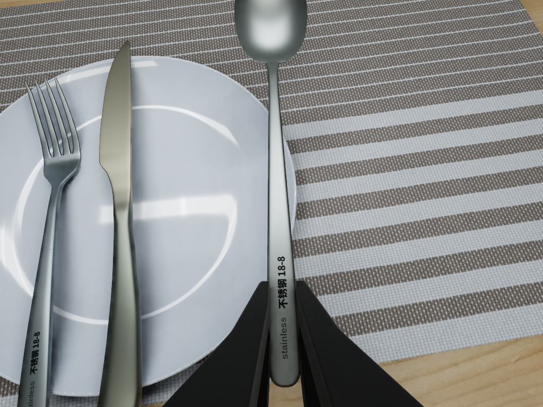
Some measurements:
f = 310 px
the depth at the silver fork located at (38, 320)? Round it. 15 centimetres
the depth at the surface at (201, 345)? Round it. 15 centimetres
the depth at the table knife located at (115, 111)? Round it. 19 centimetres
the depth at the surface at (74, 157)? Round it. 20 centimetres
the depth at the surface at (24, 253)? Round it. 18 centimetres
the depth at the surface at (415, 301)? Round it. 17 centimetres
